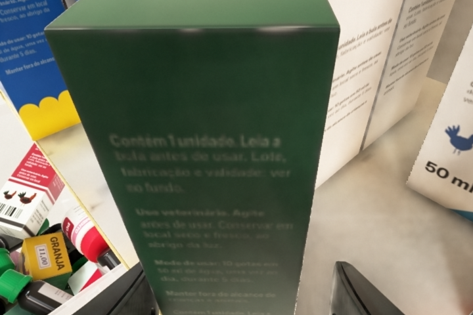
Give the end-effector-frame move to the spot at (404, 54), all three parts.
Right: 6.8 centimeters; up: 4.5 centimeters; forward: 8.3 centimeters
How far ahead of the fingertips, along the approach axis, is the spot at (325, 175)?
Approx. 6.5 centimeters
Right or left: which way to slide the gripper toward the spot at (325, 175)?
Right
